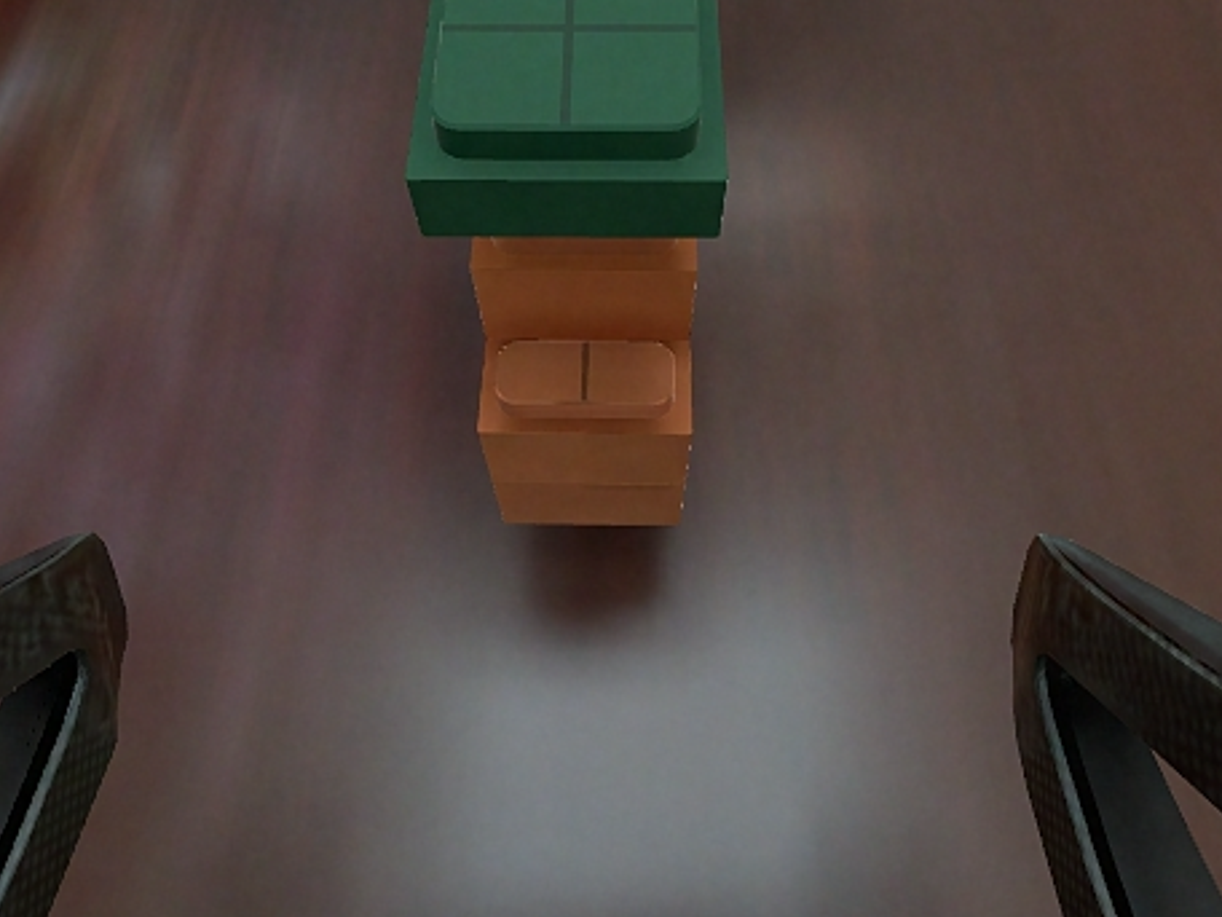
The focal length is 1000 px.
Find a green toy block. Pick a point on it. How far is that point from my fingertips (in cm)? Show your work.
Where the fingertips would meet: at (559, 589), depth ~ 10.6 cm
Green toy block: at (628, 84), depth ~ 9.7 cm
Ahead = object depth - fingertip depth = 9.7 - 10.6 = -0.9 cm
Right of the fingertips ~ 0.7 cm
Down from the fingertips ~ -5.1 cm
Straight-line distance = sqrt(ahead**2 + right**2 + down**2) = sqrt((-0.9)**2 + 0.7**2 + (-5.1)**2) = 5.2 cm
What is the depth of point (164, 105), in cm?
26.7
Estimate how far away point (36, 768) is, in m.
0.09
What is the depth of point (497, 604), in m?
0.20
